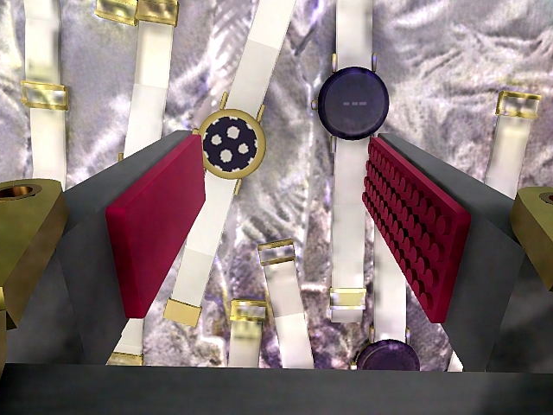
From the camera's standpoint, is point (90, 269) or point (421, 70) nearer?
point (90, 269)

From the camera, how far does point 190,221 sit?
93 mm

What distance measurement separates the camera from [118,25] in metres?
0.176

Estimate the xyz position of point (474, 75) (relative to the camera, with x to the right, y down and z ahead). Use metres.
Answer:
(0.101, -0.067, 0.178)

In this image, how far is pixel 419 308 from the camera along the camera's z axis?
0.197 m

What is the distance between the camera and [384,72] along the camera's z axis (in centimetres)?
17.8

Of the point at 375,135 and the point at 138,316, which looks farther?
the point at 375,135

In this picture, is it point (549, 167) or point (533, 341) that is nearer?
point (533, 341)

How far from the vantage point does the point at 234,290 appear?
0.642 feet

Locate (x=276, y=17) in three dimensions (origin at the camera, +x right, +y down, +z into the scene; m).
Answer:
(0.000, -0.094, 0.173)

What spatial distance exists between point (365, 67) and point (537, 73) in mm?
90

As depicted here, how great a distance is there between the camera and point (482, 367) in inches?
1.95

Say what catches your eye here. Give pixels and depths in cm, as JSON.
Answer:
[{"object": "watch", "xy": [363, 94], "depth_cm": 17.0}]

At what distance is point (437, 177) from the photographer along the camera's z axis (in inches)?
2.60

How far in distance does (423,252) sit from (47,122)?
19.0cm

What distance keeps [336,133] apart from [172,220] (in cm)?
11.7

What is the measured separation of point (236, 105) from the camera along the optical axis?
176mm

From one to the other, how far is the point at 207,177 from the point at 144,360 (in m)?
0.114
